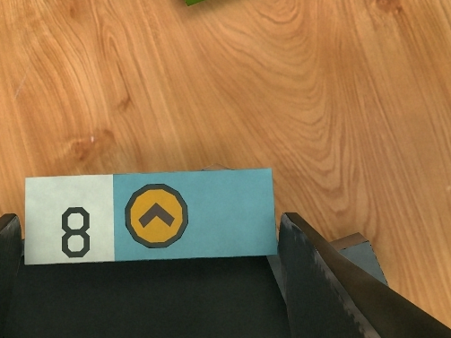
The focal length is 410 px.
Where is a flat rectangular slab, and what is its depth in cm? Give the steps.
Position in the image: (149, 221)
Endpoints: (25, 221), (275, 211)
Size in pixels = √((275 - 25)² + (221 - 211)²) = 250 px
Actual size ≈ 7.6 cm
Depth = focal length · actual size / size in pixels = 410 · 7.6 / 250 = 12.5 cm
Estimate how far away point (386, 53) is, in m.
0.199
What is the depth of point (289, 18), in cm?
20.9
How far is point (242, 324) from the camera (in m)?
0.159
